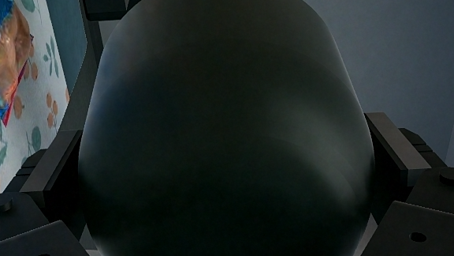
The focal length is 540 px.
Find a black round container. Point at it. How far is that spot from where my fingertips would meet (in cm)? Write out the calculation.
Where the fingertips would meet: at (222, 149), depth ≈ 15.3 cm
Black round container: at (173, 156), depth ≈ 10.2 cm
Forward = object depth - fingertip depth = 10.2 - 15.3 = -5.1 cm
Right of the fingertips ≈ -1.0 cm
Down from the fingertips ≈ -0.4 cm
Total distance = √(forward² + right² + down²) = √((-5.1)² + (-1.0)² + (-0.4)²) = 5.2 cm
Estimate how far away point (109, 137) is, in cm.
11.2
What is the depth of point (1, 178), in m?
0.528
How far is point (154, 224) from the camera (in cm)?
10.5
